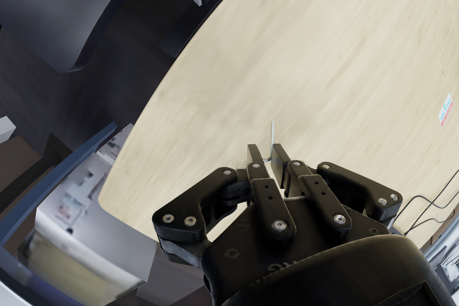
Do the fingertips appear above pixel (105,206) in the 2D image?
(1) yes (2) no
(1)
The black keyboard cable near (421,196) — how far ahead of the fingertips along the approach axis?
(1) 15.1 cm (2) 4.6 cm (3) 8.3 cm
(2)
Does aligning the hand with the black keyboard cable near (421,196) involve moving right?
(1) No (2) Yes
(2)
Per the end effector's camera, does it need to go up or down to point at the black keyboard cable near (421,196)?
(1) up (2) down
(2)
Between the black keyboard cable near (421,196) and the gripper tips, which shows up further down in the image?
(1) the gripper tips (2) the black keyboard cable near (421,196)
(2)
